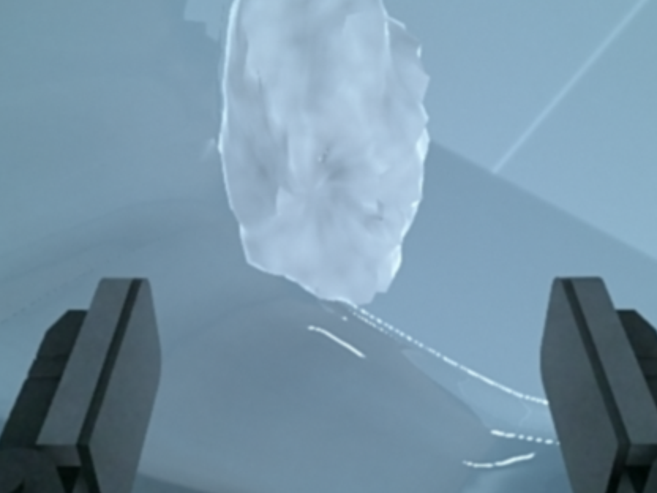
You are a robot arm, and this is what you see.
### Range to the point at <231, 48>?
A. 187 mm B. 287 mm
A

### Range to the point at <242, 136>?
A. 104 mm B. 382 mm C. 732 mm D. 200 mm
D

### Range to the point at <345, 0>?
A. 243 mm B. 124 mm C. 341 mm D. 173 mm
D

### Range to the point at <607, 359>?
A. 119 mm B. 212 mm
A

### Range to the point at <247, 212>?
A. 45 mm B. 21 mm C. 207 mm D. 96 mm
C

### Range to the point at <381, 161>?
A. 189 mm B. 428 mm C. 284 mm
A

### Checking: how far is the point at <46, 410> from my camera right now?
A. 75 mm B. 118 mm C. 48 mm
B

